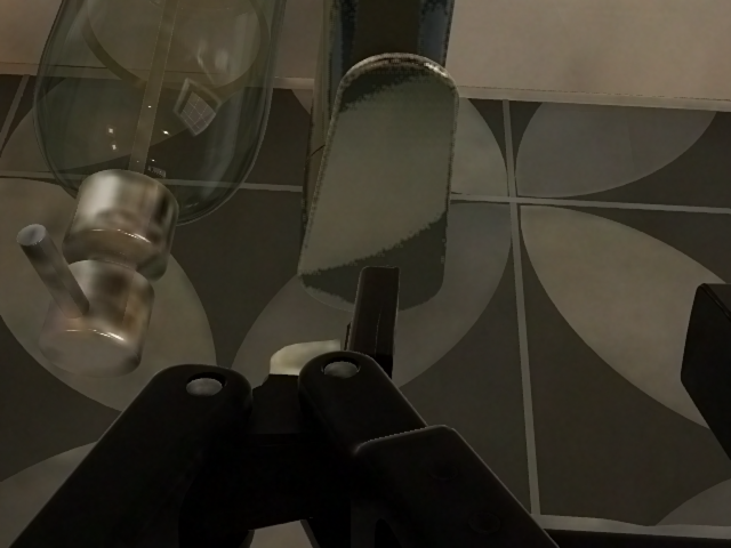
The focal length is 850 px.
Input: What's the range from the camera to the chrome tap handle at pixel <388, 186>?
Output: 226mm
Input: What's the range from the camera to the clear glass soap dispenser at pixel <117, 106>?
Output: 245mm
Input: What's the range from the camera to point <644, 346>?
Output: 325mm
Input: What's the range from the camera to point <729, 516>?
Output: 287mm
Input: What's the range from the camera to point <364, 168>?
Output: 220mm
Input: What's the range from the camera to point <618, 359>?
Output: 321mm
